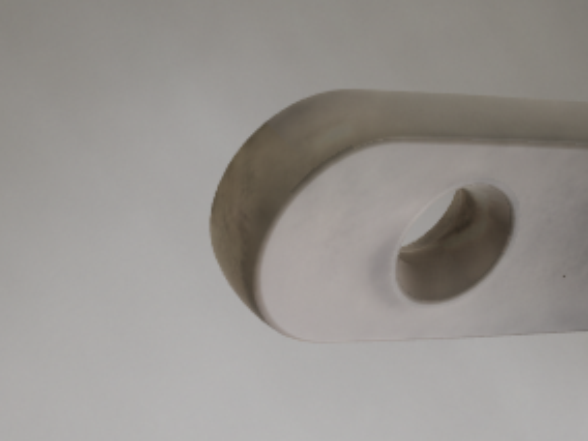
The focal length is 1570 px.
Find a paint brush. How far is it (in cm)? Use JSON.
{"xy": [324, 216], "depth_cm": 14.3}
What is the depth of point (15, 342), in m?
0.22
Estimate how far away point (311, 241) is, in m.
0.14
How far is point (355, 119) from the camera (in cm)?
14.2
